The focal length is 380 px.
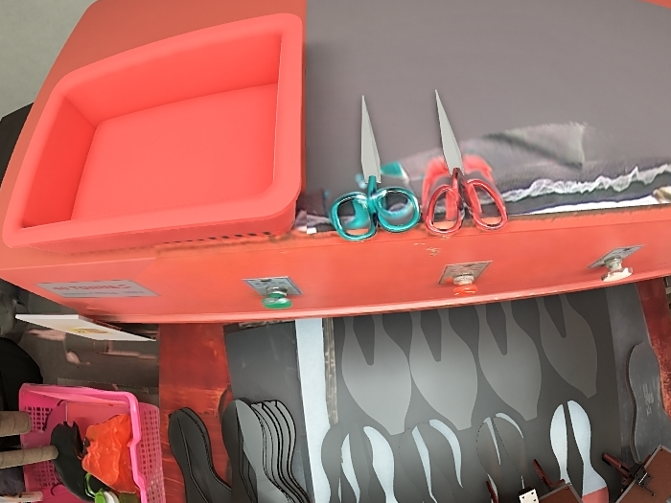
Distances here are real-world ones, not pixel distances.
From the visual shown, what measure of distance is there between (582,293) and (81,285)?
0.899m

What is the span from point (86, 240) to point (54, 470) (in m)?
1.012

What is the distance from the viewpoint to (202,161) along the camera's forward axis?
0.417 m

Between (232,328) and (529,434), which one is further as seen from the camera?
(232,328)

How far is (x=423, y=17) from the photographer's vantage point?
1.552 feet

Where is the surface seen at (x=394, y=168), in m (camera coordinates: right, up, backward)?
(0.062, 0.088, -0.388)

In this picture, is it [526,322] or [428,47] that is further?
[526,322]

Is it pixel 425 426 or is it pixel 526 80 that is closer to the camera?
pixel 526 80

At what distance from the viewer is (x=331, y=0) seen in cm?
50.8

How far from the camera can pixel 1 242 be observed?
0.431 metres

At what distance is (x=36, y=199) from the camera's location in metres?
0.357

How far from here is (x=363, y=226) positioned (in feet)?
1.211

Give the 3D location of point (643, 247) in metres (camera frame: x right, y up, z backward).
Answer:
(0.450, 0.002, -0.421)

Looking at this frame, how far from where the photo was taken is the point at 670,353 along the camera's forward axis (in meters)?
0.606

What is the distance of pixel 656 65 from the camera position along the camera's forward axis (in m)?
0.412

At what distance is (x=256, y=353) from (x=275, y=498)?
29.1 cm

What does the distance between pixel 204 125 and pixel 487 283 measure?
1.497ft
